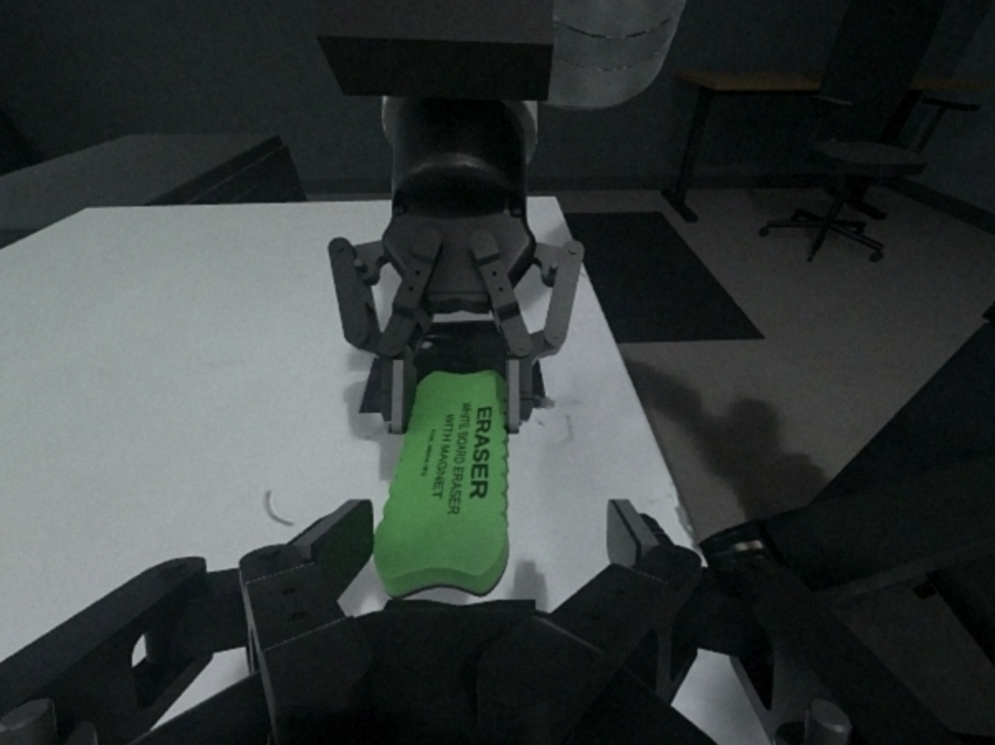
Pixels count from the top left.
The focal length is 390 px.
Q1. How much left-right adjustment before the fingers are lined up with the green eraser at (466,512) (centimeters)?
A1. 1.2 centimeters left

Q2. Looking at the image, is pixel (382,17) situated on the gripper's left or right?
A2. left

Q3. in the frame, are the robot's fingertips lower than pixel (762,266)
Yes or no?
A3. yes

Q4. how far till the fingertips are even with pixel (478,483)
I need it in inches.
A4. 1.1 inches

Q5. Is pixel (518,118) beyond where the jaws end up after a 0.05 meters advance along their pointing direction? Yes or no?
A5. yes

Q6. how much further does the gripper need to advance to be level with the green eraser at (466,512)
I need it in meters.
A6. 0.015 meters

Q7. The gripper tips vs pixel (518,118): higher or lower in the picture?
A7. lower

